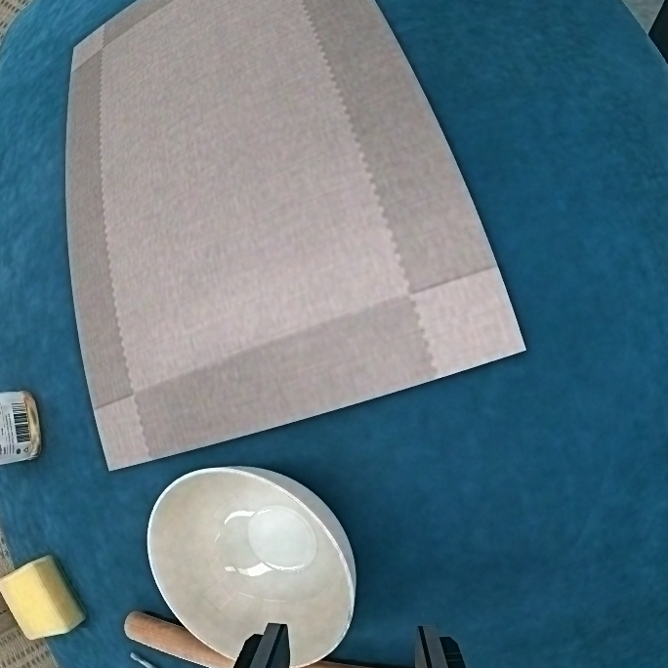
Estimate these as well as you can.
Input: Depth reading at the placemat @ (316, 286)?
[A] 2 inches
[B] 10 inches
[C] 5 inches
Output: B
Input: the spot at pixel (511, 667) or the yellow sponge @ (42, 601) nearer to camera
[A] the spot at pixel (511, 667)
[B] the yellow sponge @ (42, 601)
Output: A
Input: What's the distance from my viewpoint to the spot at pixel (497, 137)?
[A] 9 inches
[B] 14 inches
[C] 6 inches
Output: A
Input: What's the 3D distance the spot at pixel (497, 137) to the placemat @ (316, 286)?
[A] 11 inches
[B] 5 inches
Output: B
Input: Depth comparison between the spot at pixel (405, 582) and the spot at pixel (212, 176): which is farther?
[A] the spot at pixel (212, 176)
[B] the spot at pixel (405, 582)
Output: A
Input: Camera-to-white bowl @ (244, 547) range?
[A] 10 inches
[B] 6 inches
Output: A
